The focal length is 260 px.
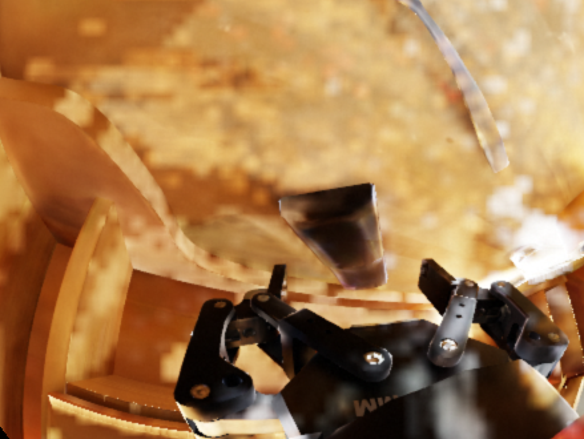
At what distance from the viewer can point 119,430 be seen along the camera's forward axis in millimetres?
78

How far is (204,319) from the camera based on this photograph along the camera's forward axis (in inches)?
3.66

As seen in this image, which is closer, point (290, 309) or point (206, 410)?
point (206, 410)

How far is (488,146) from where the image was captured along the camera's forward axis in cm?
12.4

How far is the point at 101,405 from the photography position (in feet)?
0.300

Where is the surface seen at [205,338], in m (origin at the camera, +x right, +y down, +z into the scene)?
(-0.031, 0.042, 0.082)

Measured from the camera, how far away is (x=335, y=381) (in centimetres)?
6.6

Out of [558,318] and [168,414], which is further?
[558,318]

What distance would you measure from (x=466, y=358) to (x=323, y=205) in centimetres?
12.0

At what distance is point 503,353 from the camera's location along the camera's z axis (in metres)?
0.061

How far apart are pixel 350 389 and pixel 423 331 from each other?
3.9cm

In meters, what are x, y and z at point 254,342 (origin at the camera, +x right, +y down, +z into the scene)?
(-0.017, 0.055, 0.107)

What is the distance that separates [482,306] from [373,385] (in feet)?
0.267

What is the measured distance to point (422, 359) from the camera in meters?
0.068

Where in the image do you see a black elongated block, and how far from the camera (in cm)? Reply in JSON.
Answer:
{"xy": [349, 238], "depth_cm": 18.3}

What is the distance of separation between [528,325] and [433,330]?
0.043 meters

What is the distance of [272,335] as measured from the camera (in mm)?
109
